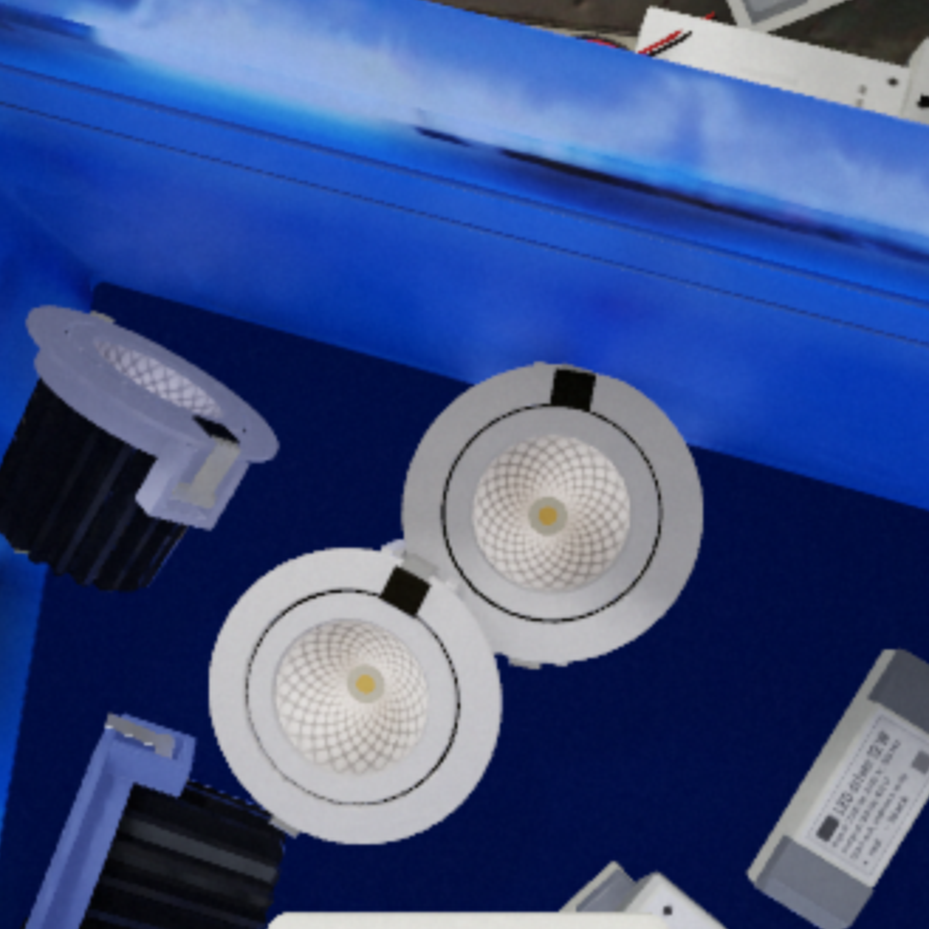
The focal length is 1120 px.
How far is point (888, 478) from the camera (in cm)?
35.4
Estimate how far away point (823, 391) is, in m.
0.279
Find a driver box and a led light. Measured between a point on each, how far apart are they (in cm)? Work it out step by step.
Driver box: pixel (856, 817), depth ≈ 36.2 cm
Led light: pixel (509, 475), depth ≈ 33.9 cm
Gap in the image plane ≈ 15.8 cm
Depth gap = 36.2 − 33.9 = 2.3 cm
Straight-line distance = √(gap in the image plane² + depth gap²) = √(15.8² + 2.3²) = 16.0 cm
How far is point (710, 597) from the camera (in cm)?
39.0
